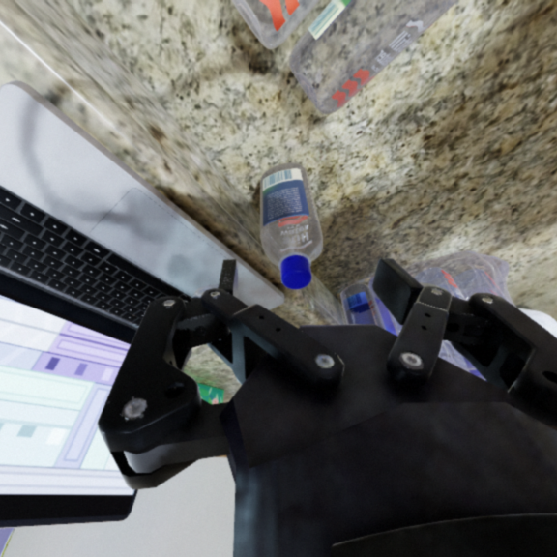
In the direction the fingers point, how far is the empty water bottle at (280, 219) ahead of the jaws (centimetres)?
10.0 centimeters
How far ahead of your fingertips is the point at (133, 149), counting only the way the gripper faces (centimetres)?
9.2 centimeters
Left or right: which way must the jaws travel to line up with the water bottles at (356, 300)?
Right
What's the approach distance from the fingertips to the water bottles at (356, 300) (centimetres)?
25.8 centimeters
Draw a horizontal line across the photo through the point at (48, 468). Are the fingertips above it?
Yes
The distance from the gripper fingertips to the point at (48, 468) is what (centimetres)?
35.8 centimeters
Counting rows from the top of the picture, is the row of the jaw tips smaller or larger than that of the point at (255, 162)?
Larger
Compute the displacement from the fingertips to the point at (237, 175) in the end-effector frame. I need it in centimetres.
Left: 5.1 centimeters, up: 3.0 centimeters, forward: 22.6 centimeters
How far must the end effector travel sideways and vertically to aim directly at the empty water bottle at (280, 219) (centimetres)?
Left: 0.4 centimeters, up: 0.3 centimeters
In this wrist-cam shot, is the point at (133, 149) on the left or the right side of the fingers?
Left
